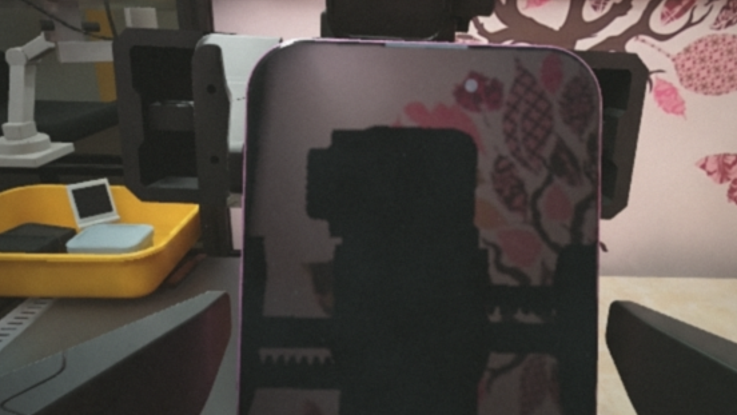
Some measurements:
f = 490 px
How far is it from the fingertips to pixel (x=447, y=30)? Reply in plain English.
That's about 5.1 inches.
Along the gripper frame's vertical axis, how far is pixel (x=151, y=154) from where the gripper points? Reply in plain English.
You'd move 0.8 inches up.
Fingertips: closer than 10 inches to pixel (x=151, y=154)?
yep
